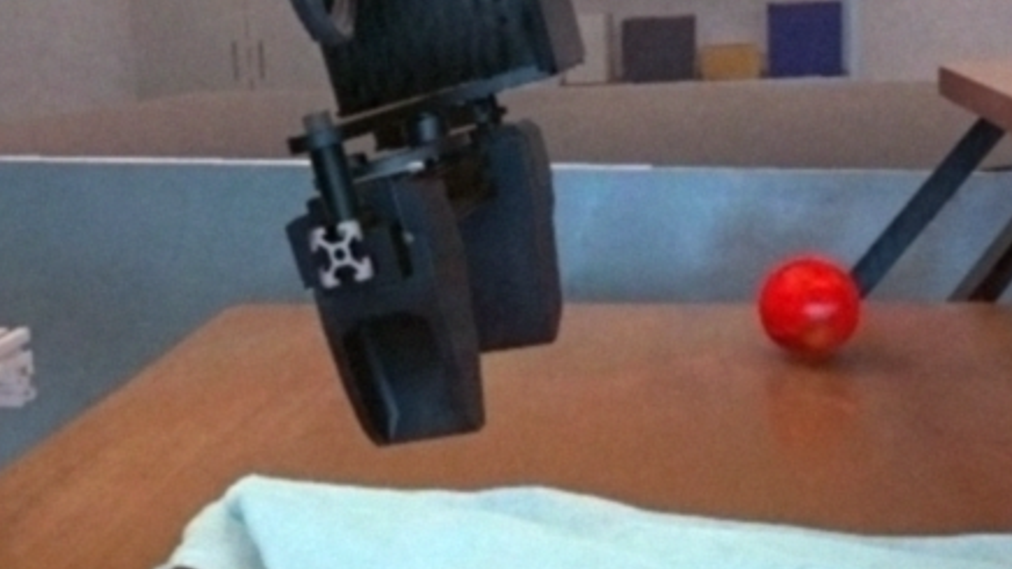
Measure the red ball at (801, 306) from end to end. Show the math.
Real size ~ 4.5 cm
Edges: (759, 306), (860, 306)
Apparent size = 860 - 759 = 101 px
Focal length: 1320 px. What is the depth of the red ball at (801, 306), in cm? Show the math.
Distance = focal length * real size / apparent size = 1320 * 4.5 / 101 = 58.8 cm
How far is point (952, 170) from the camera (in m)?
0.686
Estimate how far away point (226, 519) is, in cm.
44.8
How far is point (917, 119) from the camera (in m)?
1.048
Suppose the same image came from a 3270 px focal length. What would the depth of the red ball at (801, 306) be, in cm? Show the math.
Distance = focal length * real size / apparent size = 3270 * 4.5 / 101 = 145.7 cm
